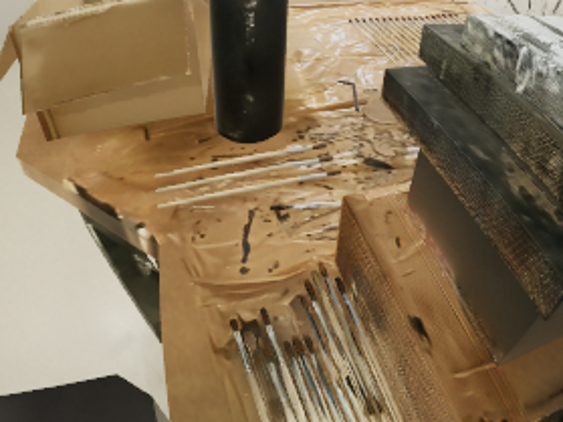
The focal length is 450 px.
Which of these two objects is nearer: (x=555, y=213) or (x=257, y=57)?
(x=555, y=213)

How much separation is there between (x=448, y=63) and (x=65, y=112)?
422 mm

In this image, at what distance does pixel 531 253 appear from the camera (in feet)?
0.477

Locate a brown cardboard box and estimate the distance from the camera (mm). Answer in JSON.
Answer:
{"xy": [103, 53], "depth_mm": 391}

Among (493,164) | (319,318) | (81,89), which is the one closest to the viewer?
(493,164)

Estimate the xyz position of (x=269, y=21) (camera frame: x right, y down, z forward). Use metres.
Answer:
(-0.007, -0.102, 0.226)

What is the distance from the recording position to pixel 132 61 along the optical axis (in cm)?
39.4

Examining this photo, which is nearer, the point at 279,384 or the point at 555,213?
the point at 555,213

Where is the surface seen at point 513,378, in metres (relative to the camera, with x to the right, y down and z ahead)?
(0.126, 0.090, 0.209)

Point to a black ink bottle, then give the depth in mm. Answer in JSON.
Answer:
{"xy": [259, 21], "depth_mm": 223}

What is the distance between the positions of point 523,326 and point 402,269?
0.089 m

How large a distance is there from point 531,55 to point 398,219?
0.156 m

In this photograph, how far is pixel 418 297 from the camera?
0.249 meters

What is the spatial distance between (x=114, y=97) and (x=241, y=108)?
27.7 centimetres

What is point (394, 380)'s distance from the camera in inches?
10.71

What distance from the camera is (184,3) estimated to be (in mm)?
401

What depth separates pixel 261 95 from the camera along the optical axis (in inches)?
9.94

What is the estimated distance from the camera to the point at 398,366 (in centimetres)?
26.2

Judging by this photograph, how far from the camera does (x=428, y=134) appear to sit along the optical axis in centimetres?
20.3
